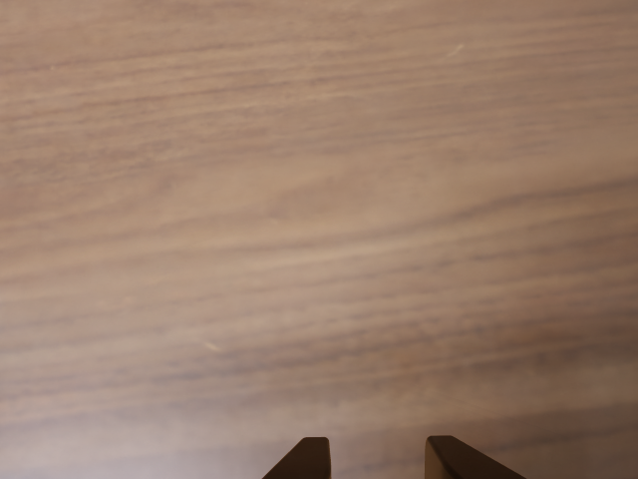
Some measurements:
Find the depth of the spot at (16, 125).
A: 94.2 cm B: 59.7 cm C: 37.9 cm D: 24.0 cm
D
Find the depth of the spot at (517, 365).
A: 10.4 cm B: 21.0 cm C: 7.3 cm D: 14.8 cm
B
Find the depth of the spot at (414, 375).
A: 43.4 cm B: 21.1 cm
B
How far left or right of the fingertips is the spot at (16, 125)?
A: right: 11.7 cm B: left: 11.7 cm
B
Determine the left-right offset of the spot at (414, 375) from the fingertips.
A: left: 2.3 cm B: right: 2.3 cm
B
The gripper needs to line up with the spot at (517, 365); what side-to-side move does that take?
A: right: 5.6 cm B: left: 5.6 cm
A
